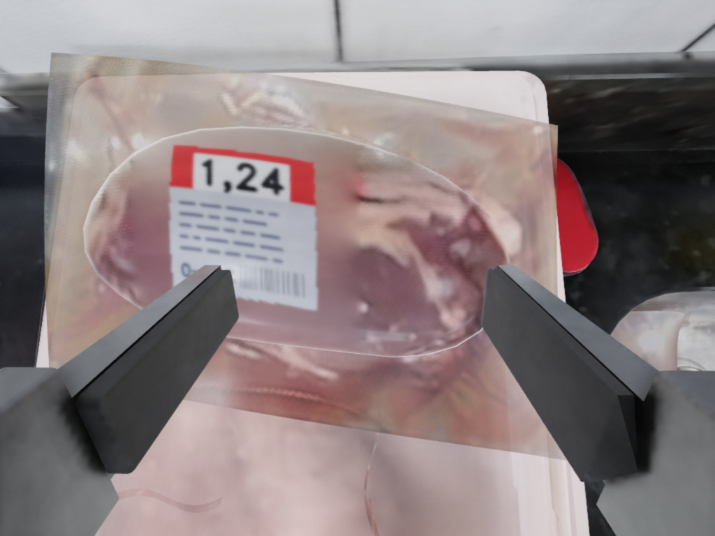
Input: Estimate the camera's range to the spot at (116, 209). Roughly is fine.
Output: 16 cm
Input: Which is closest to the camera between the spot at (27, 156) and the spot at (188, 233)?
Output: The spot at (188, 233)
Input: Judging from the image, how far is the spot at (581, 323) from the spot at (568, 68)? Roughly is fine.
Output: 25 cm
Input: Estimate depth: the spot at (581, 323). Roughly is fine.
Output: 5 cm
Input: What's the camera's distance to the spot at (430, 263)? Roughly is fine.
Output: 15 cm
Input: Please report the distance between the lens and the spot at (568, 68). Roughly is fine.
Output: 22 cm
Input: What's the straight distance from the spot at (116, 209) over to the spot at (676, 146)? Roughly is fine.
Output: 47 cm
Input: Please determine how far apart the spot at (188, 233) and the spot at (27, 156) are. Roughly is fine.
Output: 31 cm
